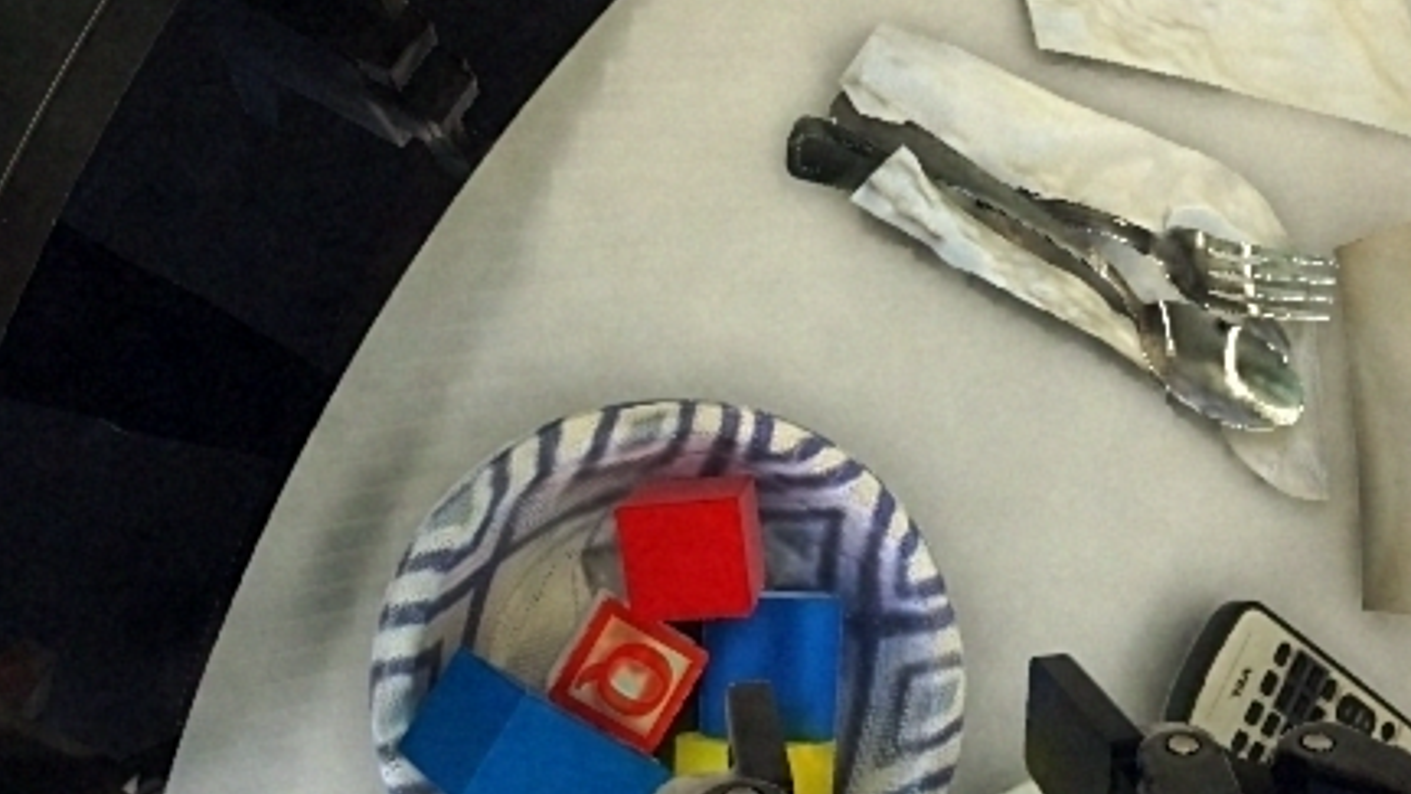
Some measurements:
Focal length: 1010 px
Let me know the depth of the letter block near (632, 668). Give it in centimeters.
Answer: 24.5
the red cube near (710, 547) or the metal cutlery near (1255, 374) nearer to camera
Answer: red cube
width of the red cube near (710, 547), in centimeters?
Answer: 3.5
